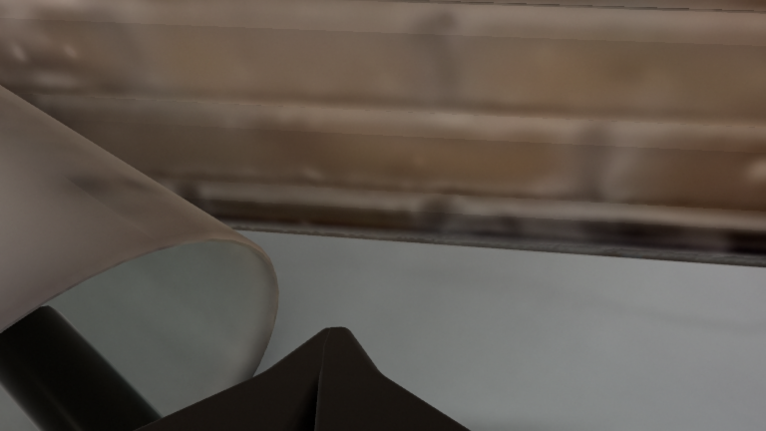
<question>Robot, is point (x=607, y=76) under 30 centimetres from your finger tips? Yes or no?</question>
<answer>yes</answer>
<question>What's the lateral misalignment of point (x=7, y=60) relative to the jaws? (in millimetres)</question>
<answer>Roughly 144 millimetres left for point (x=7, y=60).</answer>
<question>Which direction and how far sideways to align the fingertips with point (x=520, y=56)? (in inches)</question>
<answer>From here, 2.3 inches right.</answer>
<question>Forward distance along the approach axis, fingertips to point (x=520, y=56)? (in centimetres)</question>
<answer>That'd be 18.6 centimetres.</answer>
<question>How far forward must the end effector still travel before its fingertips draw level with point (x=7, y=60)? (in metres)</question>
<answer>Around 0.216 metres forward.</answer>
